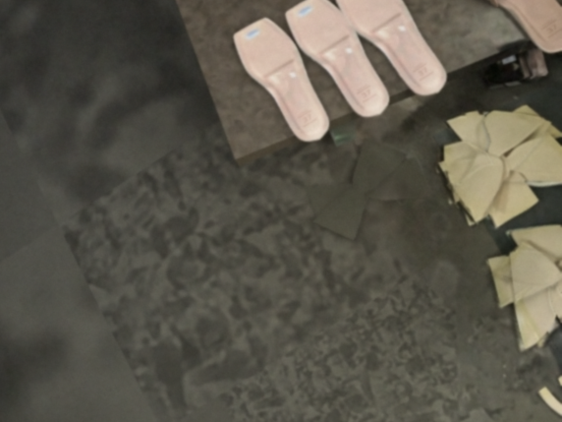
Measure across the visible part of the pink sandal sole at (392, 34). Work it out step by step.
True size ≈ 7.1 cm
Edges: (379, 48), (411, 17)
Apparent size = √((411 - 379)² + (48 - 17)²) = 45 px
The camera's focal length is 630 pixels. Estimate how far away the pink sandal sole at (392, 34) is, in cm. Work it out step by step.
Depth = focal length · true size / apparent size = 630 · 7.1 / 45 = 99.4 cm
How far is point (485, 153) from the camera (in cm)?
111.9
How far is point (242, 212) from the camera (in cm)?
120.9
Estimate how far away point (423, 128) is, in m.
1.168
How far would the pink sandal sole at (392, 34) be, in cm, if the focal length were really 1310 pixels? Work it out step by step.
Depth = focal length · true size / apparent size = 1310 · 7.1 / 45 = 206.7 cm
